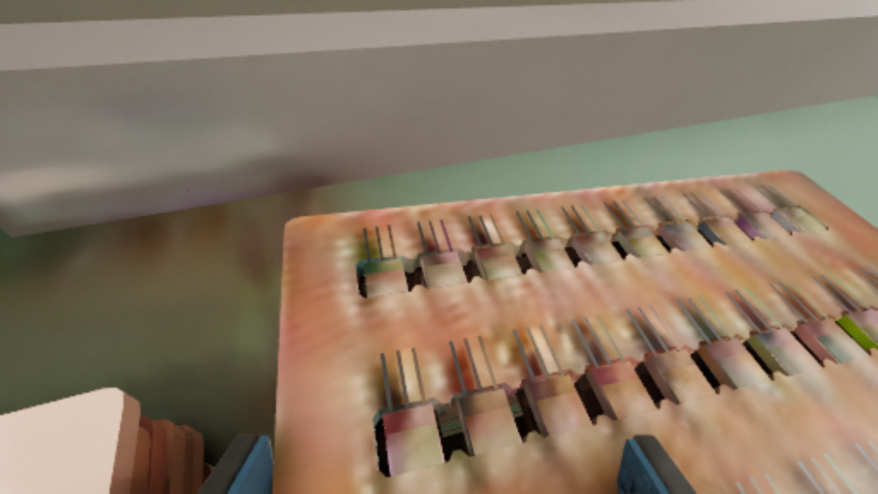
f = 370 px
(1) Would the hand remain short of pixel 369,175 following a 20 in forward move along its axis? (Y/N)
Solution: N.
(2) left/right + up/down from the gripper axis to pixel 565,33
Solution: Right: 3.7 in, up: 6.3 in.
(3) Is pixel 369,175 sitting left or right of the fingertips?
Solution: Left.
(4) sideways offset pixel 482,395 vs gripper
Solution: Right: 0.5 in.
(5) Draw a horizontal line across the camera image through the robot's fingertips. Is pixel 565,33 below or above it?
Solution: Above.
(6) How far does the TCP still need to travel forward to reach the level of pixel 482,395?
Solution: 0.8 in.
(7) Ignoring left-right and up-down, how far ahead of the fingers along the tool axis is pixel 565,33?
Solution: 9.1 in.
